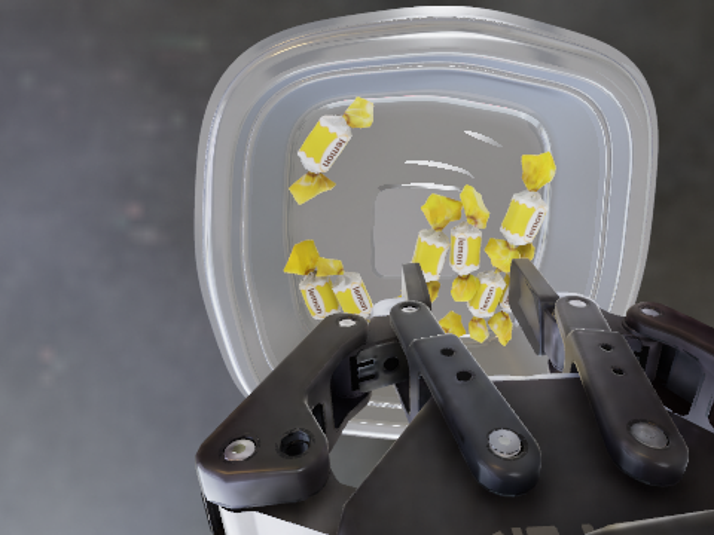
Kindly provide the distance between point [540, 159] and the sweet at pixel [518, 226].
That's roughly 3.2 cm.

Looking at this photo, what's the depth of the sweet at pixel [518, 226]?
It's 19.0 cm away.

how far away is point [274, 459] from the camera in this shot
Depth: 7.6 cm.

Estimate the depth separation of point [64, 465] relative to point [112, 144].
7.8 cm more distance.

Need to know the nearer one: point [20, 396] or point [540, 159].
Point [540, 159] is closest.

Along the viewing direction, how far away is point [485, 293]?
Close to 20.7 cm.

